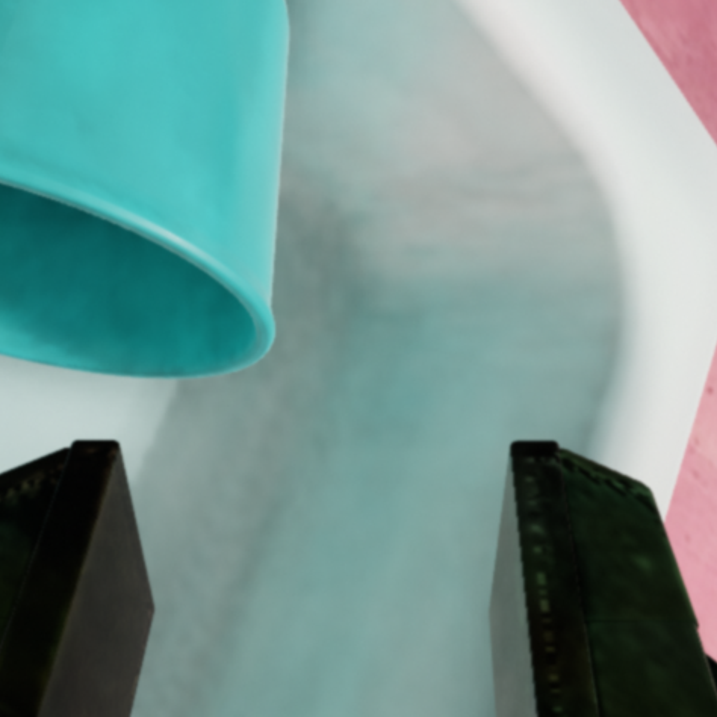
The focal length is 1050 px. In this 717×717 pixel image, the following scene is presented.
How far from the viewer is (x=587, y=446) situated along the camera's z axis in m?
0.151

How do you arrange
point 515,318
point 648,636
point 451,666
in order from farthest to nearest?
point 515,318
point 451,666
point 648,636

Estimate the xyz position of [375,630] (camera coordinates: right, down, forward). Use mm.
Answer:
(3, 41, 157)

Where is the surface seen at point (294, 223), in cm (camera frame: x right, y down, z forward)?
(-1.1, -2.4, 18.5)

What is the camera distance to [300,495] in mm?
178

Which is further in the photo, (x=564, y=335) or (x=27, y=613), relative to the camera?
(x=564, y=335)

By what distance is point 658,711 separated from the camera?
0.077 meters

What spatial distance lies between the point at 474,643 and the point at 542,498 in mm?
60

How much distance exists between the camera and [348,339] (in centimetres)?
18.8

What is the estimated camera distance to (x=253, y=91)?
0.378 feet

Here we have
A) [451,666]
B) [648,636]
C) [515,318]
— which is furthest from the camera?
[515,318]

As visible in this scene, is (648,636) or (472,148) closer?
(648,636)

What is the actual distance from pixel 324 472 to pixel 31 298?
0.057 meters

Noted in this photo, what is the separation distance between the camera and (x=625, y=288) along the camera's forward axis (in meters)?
0.155

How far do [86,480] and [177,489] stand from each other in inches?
3.05

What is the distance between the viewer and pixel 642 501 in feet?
0.305

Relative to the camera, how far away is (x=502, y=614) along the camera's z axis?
0.332 ft

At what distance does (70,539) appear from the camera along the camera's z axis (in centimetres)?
9.1

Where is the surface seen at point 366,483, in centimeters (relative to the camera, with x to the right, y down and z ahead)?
(0.1, 2.0, 17.1)

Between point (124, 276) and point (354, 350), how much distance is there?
5.1 cm

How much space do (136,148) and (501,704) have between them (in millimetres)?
63

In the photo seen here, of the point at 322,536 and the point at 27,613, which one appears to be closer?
the point at 27,613

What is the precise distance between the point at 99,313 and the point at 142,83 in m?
0.053
